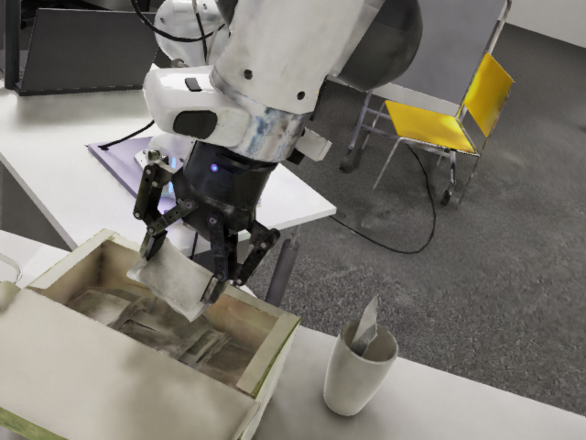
The distance from the camera to pixel 274,15 is 43.4cm.
Comparing how far pixel 84,172 and pixel 310,147 are from the camera, the nearer is pixel 310,147.
Comparing the white mug at 349,398 with the tea bag at 178,289, the nearer to the camera is the tea bag.
Out of pixel 41,55 and pixel 239,58, closest to the camera is pixel 239,58.
Depth comparison of pixel 25,131 and pixel 373,313: the farther is pixel 25,131.
